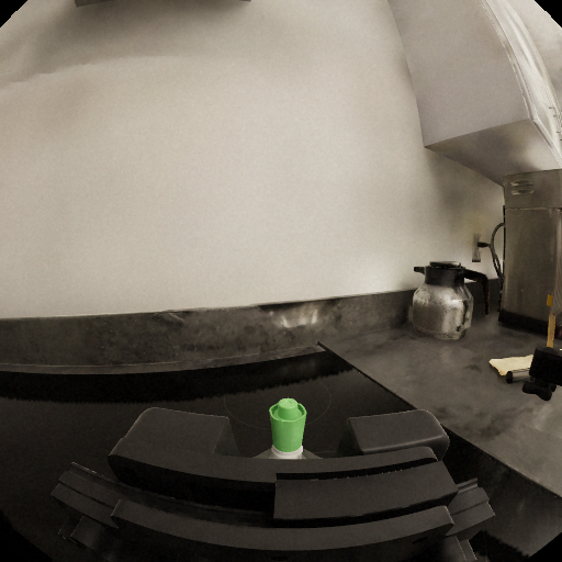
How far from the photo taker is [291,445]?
0.115 m

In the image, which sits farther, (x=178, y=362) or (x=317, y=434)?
(x=178, y=362)

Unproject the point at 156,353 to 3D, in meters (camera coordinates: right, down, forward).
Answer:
(-0.235, 0.138, 0.441)

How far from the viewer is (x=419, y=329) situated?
0.555 metres

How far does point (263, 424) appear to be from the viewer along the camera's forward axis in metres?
0.283

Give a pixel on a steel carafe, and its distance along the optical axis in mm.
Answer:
(439, 321), 501 mm

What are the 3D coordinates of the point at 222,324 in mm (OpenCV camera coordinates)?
(-111, 82, 480)

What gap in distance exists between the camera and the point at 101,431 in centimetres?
22.6

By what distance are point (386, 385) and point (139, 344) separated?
433 mm

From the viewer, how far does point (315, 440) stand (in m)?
0.251

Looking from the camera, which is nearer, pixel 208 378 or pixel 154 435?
pixel 154 435

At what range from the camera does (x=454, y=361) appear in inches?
15.65

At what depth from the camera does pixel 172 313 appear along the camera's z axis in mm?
445

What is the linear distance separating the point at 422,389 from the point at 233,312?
1.164 feet

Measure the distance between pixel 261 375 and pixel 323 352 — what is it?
0.482ft

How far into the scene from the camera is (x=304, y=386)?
0.372 m

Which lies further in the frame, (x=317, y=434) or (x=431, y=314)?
(x=431, y=314)

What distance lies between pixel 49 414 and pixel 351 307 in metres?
0.609
